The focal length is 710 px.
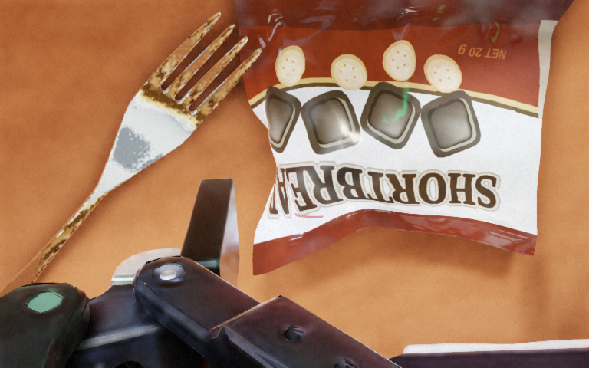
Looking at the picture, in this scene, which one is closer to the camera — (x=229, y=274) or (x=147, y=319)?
(x=147, y=319)

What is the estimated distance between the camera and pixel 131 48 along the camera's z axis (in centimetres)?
22.5

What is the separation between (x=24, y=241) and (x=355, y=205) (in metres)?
0.13

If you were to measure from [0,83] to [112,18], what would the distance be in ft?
0.14

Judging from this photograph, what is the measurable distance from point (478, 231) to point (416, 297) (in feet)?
0.20

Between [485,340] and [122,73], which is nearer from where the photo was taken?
[122,73]

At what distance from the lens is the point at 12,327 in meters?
0.10

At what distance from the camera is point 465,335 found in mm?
275

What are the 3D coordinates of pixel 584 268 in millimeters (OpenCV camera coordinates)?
(107, 31, 262)

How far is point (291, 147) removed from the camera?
0.21 meters

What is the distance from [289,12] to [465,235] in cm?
8.5

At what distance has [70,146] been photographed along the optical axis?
239 millimetres

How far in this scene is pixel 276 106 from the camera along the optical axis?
0.689 feet

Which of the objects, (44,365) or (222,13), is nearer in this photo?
(44,365)

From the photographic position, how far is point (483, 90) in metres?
0.21

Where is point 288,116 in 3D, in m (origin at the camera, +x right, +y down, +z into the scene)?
(-0.002, -0.020, 0.208)

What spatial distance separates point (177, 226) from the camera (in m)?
0.25

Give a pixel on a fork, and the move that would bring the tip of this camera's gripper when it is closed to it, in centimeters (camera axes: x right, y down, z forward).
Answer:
[146, 123], offset (-7.8, -2.1, 6.1)
